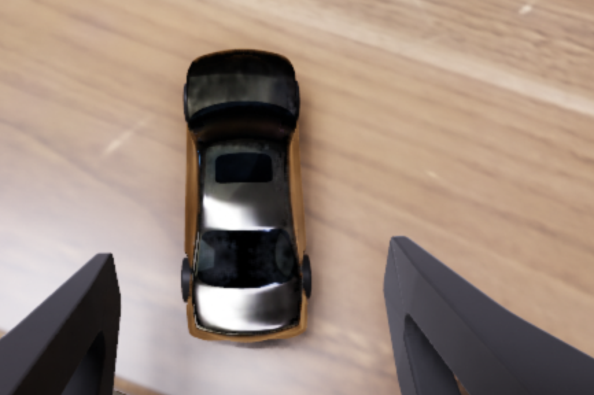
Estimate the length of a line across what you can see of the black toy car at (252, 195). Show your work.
Real size ≈ 2.8 cm
Opposite edges: (185, 195), (302, 195)
Size in the image = 302 - 185 = 117 px
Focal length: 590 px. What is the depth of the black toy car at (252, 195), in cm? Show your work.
Depth = focal length · real size / size in the image = 590 · 2.8 / 117 = 14.1 cm
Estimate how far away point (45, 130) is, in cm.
15.8
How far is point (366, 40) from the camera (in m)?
0.169
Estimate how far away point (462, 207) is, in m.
0.151
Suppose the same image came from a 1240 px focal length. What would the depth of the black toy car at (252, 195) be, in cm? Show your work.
Depth = focal length · real size / size in the image = 1240 · 2.8 / 117 = 29.7 cm
